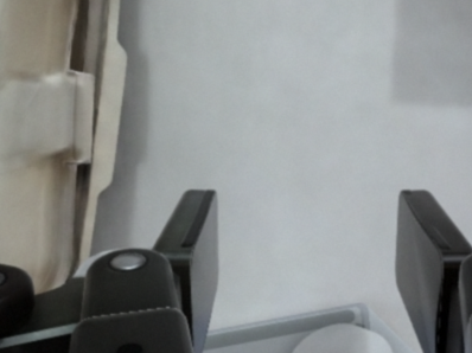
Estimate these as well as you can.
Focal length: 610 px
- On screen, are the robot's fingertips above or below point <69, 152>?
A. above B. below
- B. below
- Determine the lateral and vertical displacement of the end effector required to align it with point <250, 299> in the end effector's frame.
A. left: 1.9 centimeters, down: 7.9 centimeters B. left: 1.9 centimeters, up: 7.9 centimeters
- A. left: 1.9 centimeters, down: 7.9 centimeters
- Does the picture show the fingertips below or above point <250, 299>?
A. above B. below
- A. above
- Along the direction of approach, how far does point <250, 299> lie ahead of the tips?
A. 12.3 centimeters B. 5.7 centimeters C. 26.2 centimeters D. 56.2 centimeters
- A. 12.3 centimeters
